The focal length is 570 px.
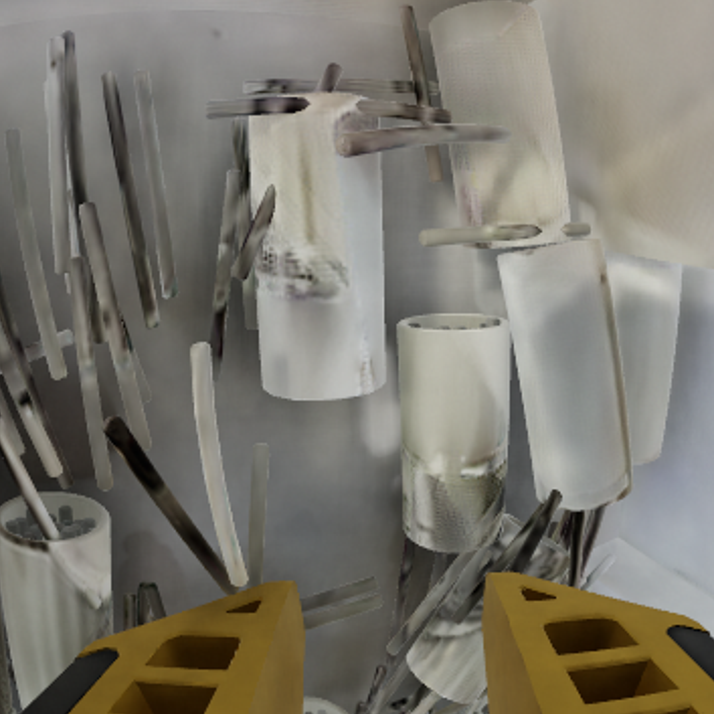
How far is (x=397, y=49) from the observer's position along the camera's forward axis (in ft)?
0.326

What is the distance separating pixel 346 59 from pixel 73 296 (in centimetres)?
6.3

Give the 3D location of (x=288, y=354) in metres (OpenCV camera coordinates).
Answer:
(-0.010, 0.000, 0.085)

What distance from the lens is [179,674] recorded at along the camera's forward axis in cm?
5.7

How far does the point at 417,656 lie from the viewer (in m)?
0.116

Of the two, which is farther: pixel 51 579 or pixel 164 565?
pixel 164 565

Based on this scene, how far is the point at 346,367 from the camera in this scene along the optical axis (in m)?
0.085

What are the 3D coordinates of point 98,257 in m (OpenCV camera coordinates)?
(-0.035, -0.014, 0.072)

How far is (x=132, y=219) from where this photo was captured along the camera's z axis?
0.279 ft

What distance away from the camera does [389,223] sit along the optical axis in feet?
0.346

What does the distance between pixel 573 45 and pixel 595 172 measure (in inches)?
1.05

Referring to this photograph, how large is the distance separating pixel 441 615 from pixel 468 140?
97mm

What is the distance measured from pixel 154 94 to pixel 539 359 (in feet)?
0.265

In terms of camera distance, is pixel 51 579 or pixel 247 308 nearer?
pixel 51 579

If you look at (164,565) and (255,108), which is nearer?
(255,108)

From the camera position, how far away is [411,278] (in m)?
0.109

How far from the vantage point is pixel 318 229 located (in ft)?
0.262
